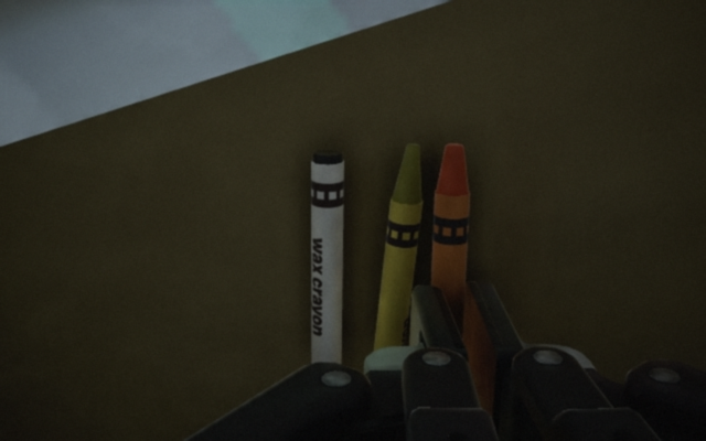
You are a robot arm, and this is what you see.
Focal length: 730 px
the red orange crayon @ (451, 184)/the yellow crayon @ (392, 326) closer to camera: the red orange crayon
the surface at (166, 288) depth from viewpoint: 19.2 cm
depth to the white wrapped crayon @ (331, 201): 17.4 cm
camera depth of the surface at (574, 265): 18.5 cm
